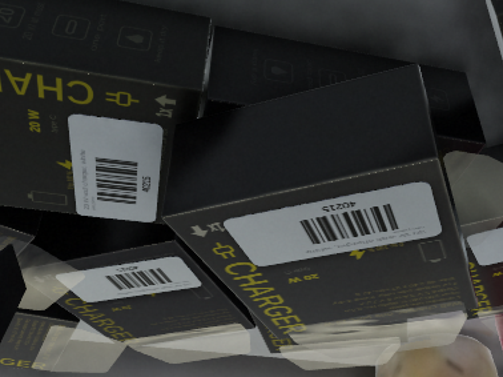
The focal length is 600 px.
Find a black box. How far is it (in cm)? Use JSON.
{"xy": [313, 203], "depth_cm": 15.5}
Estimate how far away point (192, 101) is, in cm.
17.4
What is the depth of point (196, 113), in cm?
17.8
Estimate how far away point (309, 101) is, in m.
0.17
